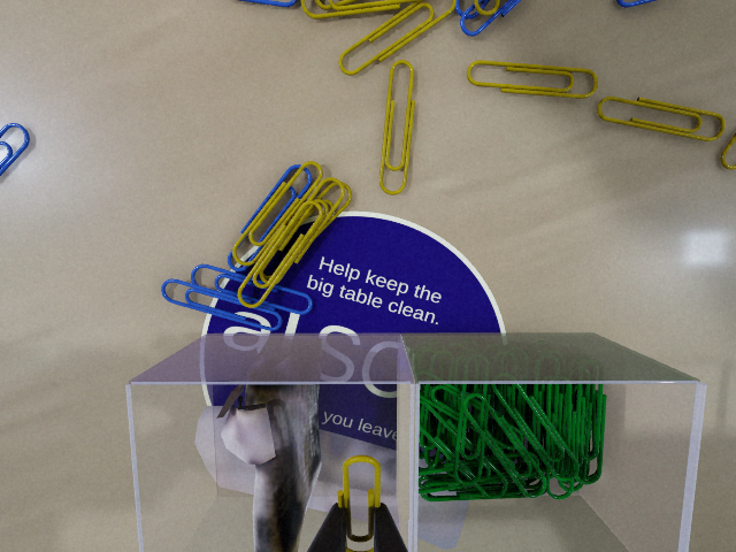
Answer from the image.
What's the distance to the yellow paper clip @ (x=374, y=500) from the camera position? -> I'd say 106mm.
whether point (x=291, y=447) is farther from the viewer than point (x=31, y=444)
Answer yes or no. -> no
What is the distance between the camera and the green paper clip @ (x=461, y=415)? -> About 151mm from the camera.
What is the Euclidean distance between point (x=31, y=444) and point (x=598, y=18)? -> Roughly 288mm in a straight line.
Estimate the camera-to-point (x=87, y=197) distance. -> Estimated at 162mm.
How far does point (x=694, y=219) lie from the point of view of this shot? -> 163mm, roughly.
